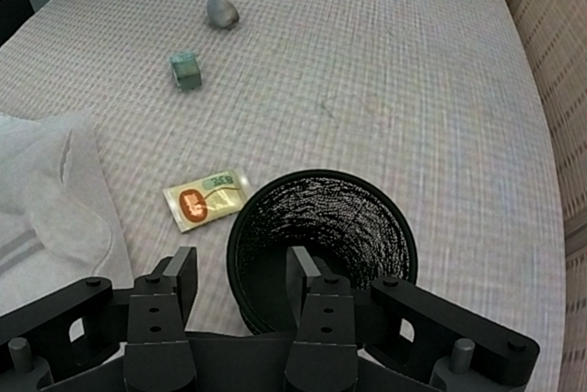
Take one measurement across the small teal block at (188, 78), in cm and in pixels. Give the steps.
Real size ≈ 2.9 cm
Edges: (184, 60), (191, 88)
Apparent size = √((191 − 184)² + (88 − 60)²) = 29 px
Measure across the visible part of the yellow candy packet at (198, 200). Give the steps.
Real size ≈ 6.5 cm
Edges: (171, 211), (248, 182)
Apparent size = √((248 − 171)² + (211 − 182)²) = 82 px
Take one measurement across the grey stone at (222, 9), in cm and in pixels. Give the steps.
Real size ≈ 3.3 cm
Edges: (210, 22), (231, 1)
Apparent size = √((231 − 210)² + (22 − 1)²) = 30 px
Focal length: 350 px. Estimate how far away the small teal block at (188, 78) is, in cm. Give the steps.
Depth = focal length × real size ÷ apparent size = 350 × 2.9 ÷ 29 = 35.0 cm
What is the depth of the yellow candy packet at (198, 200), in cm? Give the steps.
Depth = focal length × real size ÷ apparent size = 350 × 6.5 ÷ 82 = 27.7 cm
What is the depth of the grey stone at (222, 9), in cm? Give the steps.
Depth = focal length × real size ÷ apparent size = 350 × 3.3 ÷ 30 = 38.5 cm
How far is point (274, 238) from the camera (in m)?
0.236
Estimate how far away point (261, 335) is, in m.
0.077
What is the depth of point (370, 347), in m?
0.096
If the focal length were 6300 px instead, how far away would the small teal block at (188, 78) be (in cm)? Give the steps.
Depth = focal length × real size ÷ apparent size = 6300 × 2.9 ÷ 29 = 630.0 cm
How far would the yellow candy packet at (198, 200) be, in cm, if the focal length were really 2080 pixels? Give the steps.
Depth = focal length × real size ÷ apparent size = 2080 × 6.5 ÷ 82 = 164.9 cm
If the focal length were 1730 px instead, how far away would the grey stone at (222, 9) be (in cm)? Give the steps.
Depth = focal length × real size ÷ apparent size = 1730 × 3.3 ÷ 30 = 190.3 cm
